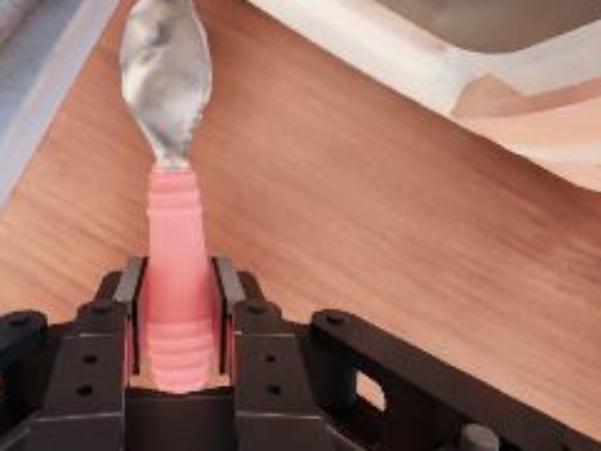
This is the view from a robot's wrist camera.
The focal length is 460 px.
What's the depth of the spoon at 158,78 in this frame? Give it in cm. No need to be exact. Answer in JSON.
Answer:
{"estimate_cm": 15}
More than 40 centimetres between the camera and pixel 504,342? Answer in JSON.
Answer:
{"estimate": false}
Relative to the camera, is pixel 390,78 nearer than pixel 529,56? Answer in JSON.
Answer:
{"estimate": false}
Pixel 163,230: more than 30 centimetres from the lens or not? Answer in JSON.
Answer:
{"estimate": false}
How far into the scene is pixel 420,143, counting from the camera? Give it in cm. No need to be exact. Answer in JSON.
Answer:
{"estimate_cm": 21}
Quick one: depth of pixel 260,193? Give it in cm. No need to be exact. Answer in JSON.
Answer:
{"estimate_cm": 19}
What depth does the camera see pixel 288,310 at? Give it in cm. No need to be exact. Answer in JSON.
Answer:
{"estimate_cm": 20}
